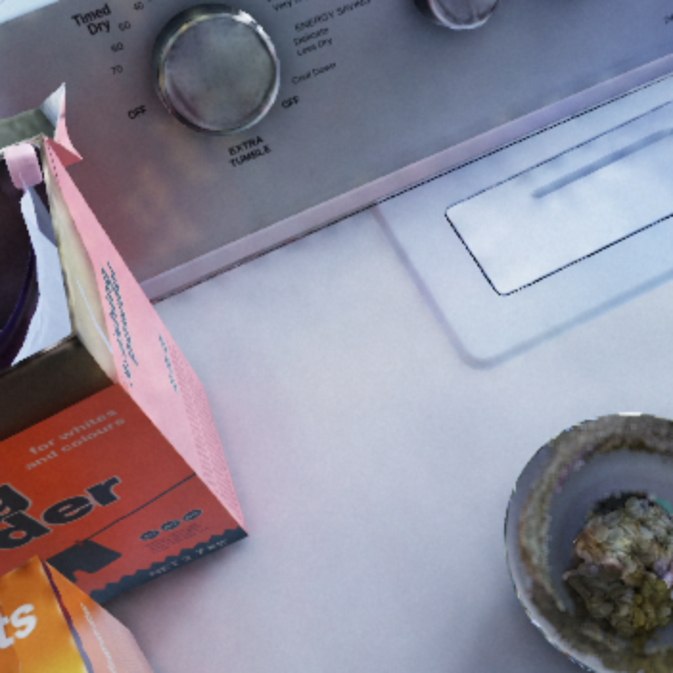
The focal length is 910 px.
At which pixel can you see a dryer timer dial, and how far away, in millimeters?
(236, 87), 512 millimeters

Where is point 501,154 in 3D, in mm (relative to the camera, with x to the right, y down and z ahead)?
(113, -124, 600)

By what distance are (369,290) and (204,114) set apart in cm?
14.6

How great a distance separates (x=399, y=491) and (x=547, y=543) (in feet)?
0.285

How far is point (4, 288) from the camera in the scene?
426 millimetres

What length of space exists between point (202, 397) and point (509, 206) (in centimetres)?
22.7

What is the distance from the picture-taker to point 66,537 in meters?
0.426

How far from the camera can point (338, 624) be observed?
18.51 inches

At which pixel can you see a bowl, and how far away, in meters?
[564,501], 0.460 meters

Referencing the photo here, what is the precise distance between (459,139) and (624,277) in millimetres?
145

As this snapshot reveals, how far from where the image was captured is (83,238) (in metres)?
0.376

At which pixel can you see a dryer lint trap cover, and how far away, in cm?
[509,232], 56.6 cm

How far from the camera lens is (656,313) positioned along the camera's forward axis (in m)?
0.524

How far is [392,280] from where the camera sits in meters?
0.570

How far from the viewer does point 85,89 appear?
51.7 cm

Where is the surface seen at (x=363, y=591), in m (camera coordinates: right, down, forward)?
(0.015, 0.131, 0.476)

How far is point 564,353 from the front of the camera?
52.2 centimetres
